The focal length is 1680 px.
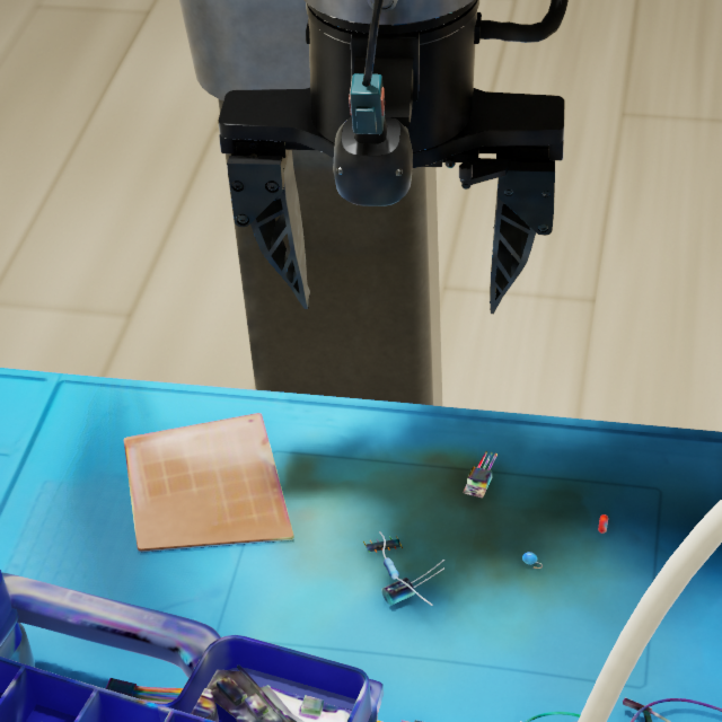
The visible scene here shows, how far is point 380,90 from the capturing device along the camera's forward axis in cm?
59.9

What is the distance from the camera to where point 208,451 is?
837mm

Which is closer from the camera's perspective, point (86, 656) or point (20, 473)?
point (86, 656)

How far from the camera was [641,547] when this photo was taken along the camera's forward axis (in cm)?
77.9

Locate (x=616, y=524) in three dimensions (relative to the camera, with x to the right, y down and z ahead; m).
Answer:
(0.121, 0.077, 0.791)

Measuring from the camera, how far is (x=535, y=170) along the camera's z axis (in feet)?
2.237

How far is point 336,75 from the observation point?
65.2 centimetres

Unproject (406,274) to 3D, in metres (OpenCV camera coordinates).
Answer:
(0.028, -0.053, 1.037)

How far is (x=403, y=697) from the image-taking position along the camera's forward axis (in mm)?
722

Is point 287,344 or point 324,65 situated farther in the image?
point 287,344

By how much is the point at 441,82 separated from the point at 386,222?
1.186 ft

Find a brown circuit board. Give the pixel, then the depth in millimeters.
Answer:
(228, 478), 822 millimeters

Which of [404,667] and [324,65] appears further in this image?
[404,667]

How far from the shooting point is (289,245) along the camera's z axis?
745mm

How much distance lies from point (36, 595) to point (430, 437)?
0.227 meters

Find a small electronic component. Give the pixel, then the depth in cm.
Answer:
[482,478], 80.8 cm

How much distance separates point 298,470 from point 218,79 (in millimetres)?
248

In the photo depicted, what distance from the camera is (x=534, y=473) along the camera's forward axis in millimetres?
819

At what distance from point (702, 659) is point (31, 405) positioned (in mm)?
367
